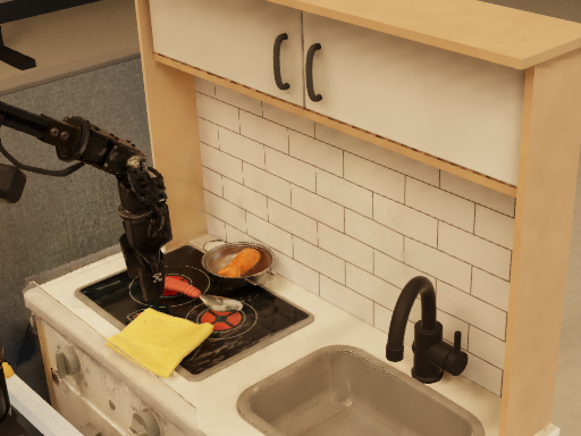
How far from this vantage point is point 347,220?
1.200 metres

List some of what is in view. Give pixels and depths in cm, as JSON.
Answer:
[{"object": "spoon", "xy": [232, 307], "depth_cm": 126.5}, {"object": "pot", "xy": [220, 258], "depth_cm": 136.1}, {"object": "orange toy", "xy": [243, 260], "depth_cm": 132.8}, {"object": "stove knob", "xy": [148, 424], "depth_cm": 115.1}, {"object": "tap lever", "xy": [459, 360], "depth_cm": 108.5}]

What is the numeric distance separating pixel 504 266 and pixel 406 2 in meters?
0.290

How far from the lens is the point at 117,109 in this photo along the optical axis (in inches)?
60.14

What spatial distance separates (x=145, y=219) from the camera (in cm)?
110.9

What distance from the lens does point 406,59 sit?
3.107 feet

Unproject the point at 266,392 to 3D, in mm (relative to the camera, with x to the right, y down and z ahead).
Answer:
(-28, 198, 1127)

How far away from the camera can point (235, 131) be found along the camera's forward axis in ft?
4.333

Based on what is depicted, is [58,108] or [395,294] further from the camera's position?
[58,108]

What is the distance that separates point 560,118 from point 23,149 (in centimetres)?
84.6

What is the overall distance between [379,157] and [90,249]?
620mm

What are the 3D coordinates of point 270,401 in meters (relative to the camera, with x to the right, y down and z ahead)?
(-0.023, 0.211, 1.138)

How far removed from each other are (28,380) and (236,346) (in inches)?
19.91

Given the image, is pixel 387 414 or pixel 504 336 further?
pixel 387 414

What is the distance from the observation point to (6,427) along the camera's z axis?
1025 millimetres

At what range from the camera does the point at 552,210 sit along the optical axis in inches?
35.93

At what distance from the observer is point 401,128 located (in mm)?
984

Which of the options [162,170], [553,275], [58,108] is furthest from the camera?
[58,108]
